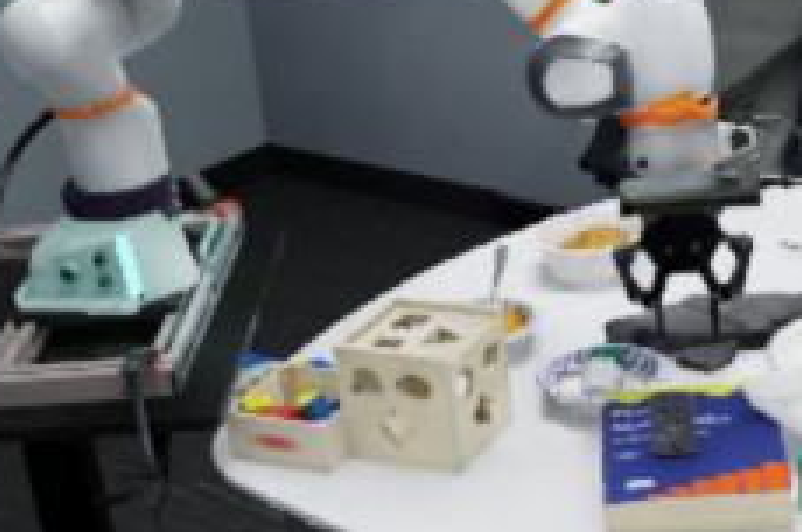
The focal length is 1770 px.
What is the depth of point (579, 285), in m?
2.322
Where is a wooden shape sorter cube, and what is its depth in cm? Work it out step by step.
Location: (376, 379)
Edges: (339, 392), (507, 377)
Apparent size = √((507 - 339)² + (392 - 377)²) = 169 px
Physical size ≈ 18.8 cm
Distance from the camera = focal length × physical size / apparent size = 1770 × 18.8 / 169 = 196.9 cm
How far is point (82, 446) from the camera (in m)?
2.294
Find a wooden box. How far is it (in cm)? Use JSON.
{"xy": [264, 442], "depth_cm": 196.3}
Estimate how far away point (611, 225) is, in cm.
238.8
